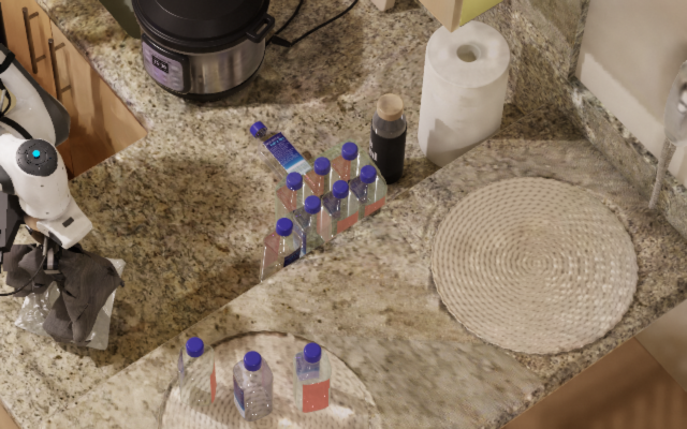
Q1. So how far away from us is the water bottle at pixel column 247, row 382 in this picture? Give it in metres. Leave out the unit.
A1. 3.47

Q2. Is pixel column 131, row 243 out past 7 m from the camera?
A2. Nope

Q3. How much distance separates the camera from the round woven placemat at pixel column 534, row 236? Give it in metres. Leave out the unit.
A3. 3.80

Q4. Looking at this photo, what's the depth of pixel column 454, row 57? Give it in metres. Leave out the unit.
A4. 3.82

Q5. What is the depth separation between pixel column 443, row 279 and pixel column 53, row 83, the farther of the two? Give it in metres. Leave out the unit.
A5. 0.87

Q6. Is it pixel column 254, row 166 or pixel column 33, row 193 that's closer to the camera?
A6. pixel column 33, row 193

